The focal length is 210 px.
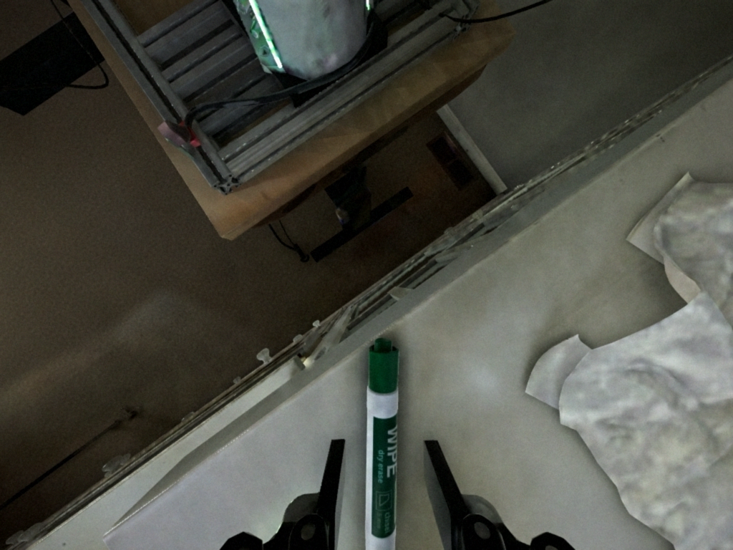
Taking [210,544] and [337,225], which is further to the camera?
[337,225]

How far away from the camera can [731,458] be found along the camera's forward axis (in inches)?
4.99

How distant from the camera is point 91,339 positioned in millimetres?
1189

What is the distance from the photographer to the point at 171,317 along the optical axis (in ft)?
3.924

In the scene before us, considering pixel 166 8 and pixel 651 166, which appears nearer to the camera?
pixel 651 166

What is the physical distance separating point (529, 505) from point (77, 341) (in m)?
2.012

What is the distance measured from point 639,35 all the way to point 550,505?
1.029m

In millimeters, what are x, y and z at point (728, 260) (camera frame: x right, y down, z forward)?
(209, -9, 124)

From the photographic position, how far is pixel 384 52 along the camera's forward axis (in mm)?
334

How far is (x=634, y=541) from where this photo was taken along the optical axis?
0.438 feet

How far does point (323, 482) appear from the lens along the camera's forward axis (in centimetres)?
8.8

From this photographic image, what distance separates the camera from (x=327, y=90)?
1.081 ft

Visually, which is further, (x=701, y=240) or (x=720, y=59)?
(x=720, y=59)

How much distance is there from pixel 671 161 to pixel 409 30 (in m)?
0.382

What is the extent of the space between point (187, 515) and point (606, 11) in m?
1.198

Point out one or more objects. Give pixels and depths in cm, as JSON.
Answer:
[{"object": "thin black pole", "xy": [124, 418], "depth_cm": 113.2}, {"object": "green marker", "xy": [376, 508], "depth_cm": 11.7}]

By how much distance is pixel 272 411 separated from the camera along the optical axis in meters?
0.137

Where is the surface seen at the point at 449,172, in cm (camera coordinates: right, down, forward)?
(47.1, -58.6, 122.4)
